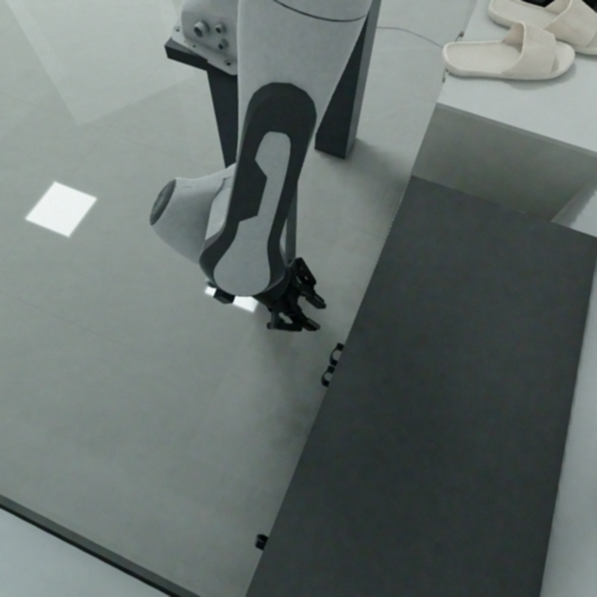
Depth comparison of the spot at pixel 15,151 and the white slipper at 547,61: the farther is the spot at pixel 15,151.
From the viewpoint of this photo, the spot at pixel 327,516 is 0.55 meters away.
The z-distance from the camera to the spot at pixel 578,478 is 0.54 meters.
The straight-line distance between the white slipper at 547,61 and the spot at pixel 204,448 is 1.32 meters.
The distance of the spot at pixel 578,478 from the spot at pixel 153,374 is about 1.27 meters.
distance from the spot at pixel 5,475 to the spot at pixel 97,146 is roughly 1.30 meters
